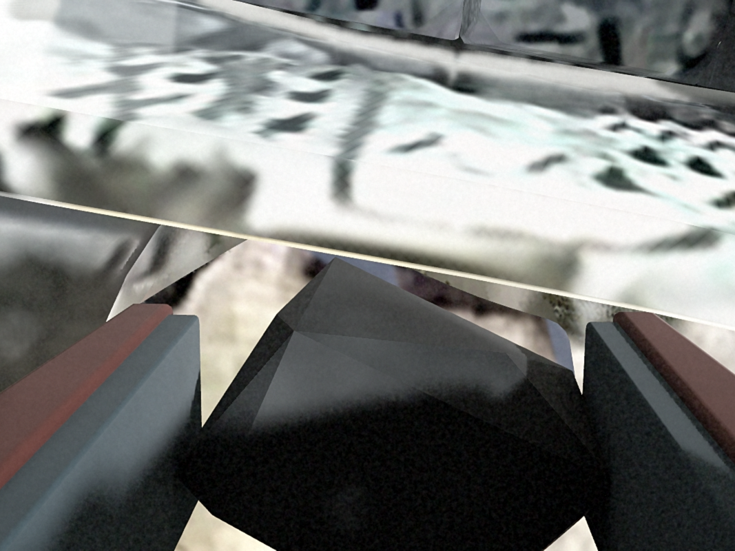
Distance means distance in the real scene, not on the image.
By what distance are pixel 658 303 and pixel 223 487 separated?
0.457 feet

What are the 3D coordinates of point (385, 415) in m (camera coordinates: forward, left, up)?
(0.092, -0.002, -0.012)

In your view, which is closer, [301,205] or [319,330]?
[319,330]

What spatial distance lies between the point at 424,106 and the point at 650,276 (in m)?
0.10

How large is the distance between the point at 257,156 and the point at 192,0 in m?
0.22

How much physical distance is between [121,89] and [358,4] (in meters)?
0.17

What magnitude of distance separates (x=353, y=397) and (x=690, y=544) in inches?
1.33

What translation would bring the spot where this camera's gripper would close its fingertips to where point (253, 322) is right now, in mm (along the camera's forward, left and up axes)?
(230, 39, -2)

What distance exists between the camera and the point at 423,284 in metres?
0.32

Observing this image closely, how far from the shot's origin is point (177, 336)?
98 mm

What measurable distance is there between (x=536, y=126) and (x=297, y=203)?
0.10 m

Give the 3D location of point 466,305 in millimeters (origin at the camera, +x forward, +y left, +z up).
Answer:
(322, -31, -9)

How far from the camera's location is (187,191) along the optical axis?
0.698ft

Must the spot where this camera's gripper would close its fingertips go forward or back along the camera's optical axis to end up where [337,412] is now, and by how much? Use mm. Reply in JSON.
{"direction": "back", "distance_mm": 17}

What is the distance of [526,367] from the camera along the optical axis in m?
0.10

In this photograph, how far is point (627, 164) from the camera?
26.1cm

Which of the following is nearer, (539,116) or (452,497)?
(452,497)

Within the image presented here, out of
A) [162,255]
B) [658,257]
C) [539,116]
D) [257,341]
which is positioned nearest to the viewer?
[658,257]

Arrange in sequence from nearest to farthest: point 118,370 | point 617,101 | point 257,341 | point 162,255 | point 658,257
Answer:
1. point 118,370
2. point 658,257
3. point 257,341
4. point 617,101
5. point 162,255

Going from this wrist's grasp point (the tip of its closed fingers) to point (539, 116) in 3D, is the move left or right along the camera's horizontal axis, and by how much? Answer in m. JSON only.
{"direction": "right", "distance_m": 0.049}

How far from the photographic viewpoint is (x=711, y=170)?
278 millimetres

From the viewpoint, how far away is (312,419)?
0.09m

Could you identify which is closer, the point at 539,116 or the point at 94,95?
the point at 94,95

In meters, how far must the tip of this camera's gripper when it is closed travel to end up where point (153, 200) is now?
0.12

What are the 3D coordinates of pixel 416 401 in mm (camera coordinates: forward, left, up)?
(91, -4, -11)

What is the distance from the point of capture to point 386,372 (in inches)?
3.58

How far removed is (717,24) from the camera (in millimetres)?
391
